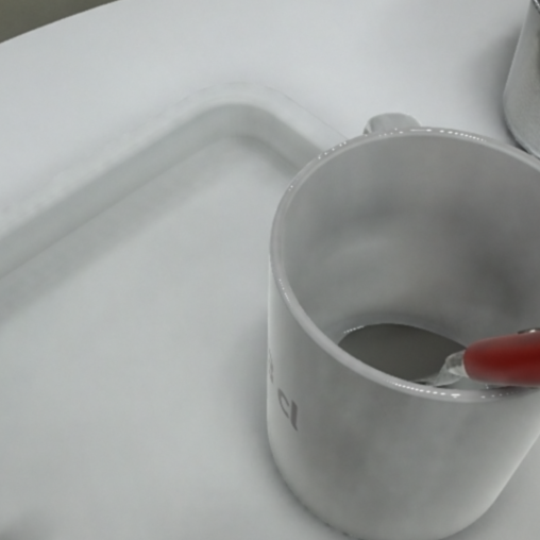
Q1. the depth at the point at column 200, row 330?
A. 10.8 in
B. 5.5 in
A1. A

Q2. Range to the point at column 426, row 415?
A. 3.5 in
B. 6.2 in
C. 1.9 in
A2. B

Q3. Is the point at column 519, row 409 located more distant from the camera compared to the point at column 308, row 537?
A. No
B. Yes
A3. A

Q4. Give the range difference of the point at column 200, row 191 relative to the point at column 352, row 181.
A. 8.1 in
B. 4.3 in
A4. B

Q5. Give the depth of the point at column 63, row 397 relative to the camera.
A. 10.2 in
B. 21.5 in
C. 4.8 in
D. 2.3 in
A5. A

